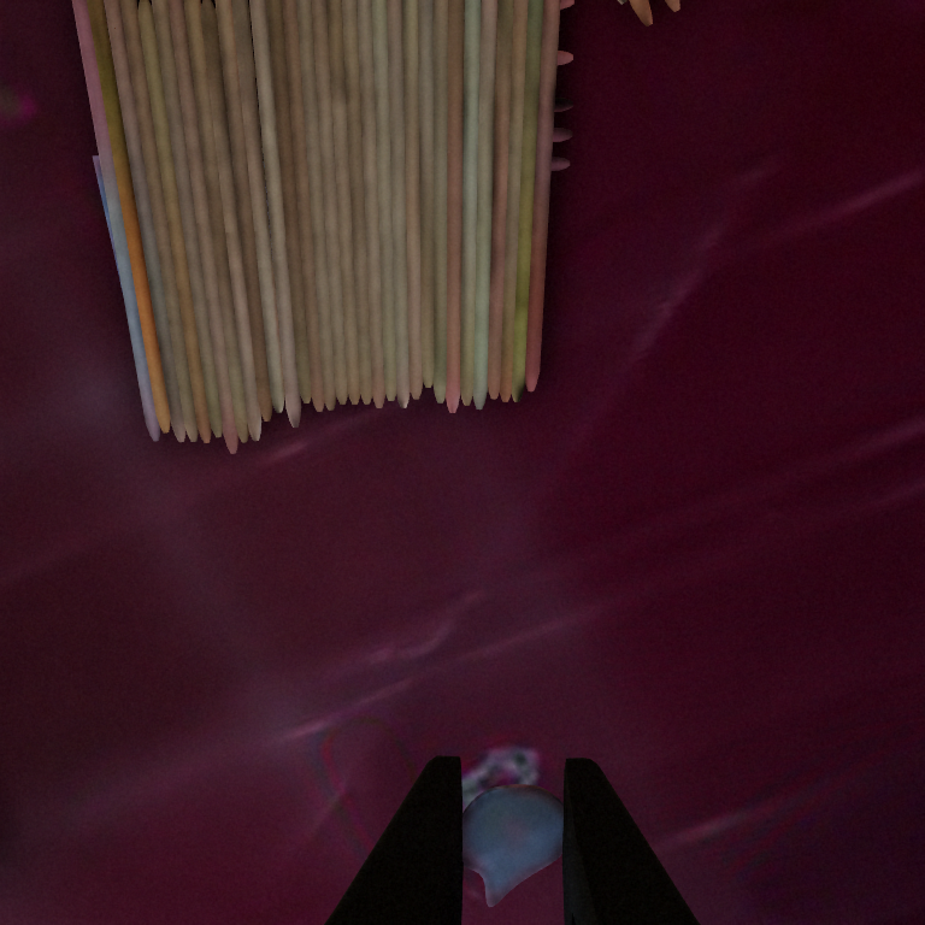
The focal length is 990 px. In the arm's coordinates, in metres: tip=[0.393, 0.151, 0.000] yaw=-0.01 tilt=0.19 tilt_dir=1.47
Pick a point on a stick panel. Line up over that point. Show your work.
Stick panel: at (218, 266)
Where the gripper would land: (506, 625)
Gap right in the picture ≈ -0.039 m
Gap up in the picture ≈ 0.054 m
Picture right, in the arm's axes = (cos(yaw), sin(yaw)) = (cos(-0.01), sin(-0.01)) = (1.000, -0.010)
Picture up, in the arm's axes = (-sin(yaw), cos(yaw)) = (0.010, 1.000)
Move = gap right × picture right + gap up × picture up = -0.039 × (1.000, -0.010) + 0.054 × (0.010, 1.000) = (-0.038, 0.054) m
Target = tip + move = (0.393, 0.151) + (-0.038, 0.054) = (0.355, 0.205) m
Length of the move = √((-0.038)² + 0.054²) = 0.066 m
Already lined up (within 0.02 m)? 0.066 ≥ 0.02, so no
